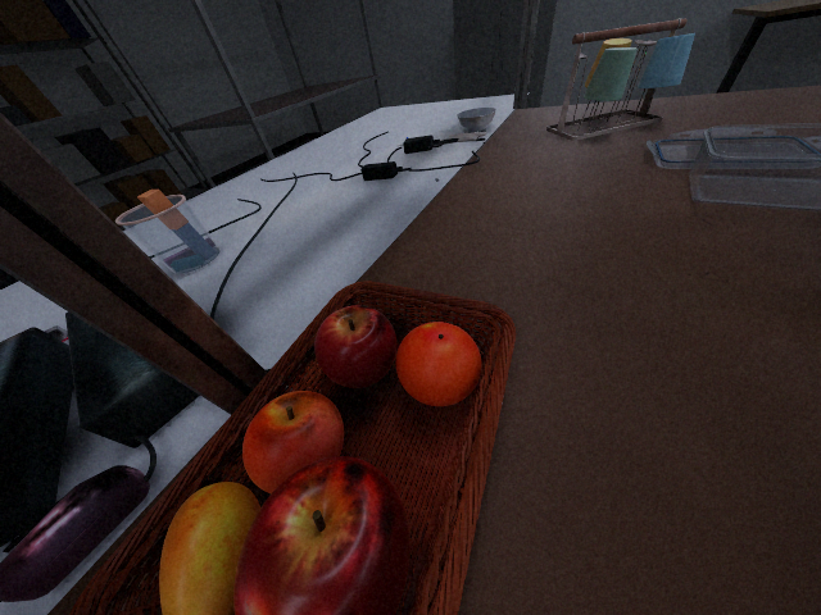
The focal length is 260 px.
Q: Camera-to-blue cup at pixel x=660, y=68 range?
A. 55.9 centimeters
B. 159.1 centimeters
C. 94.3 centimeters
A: A. 55.9 centimeters
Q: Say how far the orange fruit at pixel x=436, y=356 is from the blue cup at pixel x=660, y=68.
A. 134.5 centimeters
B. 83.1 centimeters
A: B. 83.1 centimeters
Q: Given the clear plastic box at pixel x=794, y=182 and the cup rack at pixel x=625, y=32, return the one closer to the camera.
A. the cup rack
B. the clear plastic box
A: B. the clear plastic box
